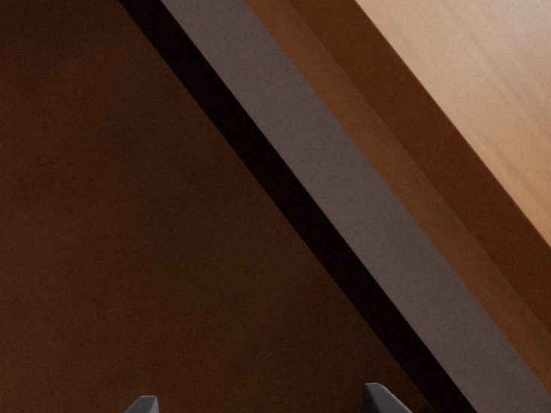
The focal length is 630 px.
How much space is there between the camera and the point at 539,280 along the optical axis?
0.590 feet

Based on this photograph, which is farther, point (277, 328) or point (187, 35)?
point (277, 328)

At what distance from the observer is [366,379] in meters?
1.094

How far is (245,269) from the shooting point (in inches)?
42.11

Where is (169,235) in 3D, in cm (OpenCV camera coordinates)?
(-17.4, 4.8, 103.0)

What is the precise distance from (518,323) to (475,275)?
1.9 centimetres

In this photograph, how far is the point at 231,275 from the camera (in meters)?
1.053

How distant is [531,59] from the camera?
0.664 feet

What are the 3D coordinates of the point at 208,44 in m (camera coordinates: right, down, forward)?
(-0.026, -0.062, 0.244)

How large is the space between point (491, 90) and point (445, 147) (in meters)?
0.024

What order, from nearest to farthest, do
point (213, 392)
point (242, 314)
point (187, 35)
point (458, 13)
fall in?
point (458, 13) → point (187, 35) → point (213, 392) → point (242, 314)

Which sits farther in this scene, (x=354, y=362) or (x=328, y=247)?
(x=354, y=362)

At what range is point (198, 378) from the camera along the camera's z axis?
95.9 centimetres

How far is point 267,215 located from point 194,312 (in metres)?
0.233

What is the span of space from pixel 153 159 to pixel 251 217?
199 mm

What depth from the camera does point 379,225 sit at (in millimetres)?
228

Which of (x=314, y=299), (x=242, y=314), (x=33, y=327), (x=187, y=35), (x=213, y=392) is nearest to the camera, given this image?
(x=187, y=35)

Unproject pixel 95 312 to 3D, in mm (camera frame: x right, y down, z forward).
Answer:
(-268, 158, 927)

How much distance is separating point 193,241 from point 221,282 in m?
0.083

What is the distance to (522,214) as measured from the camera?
0.568 ft

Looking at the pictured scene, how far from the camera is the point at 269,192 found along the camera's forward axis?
0.900ft

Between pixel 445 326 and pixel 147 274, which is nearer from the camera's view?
pixel 445 326

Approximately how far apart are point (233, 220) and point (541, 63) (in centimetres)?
90.8
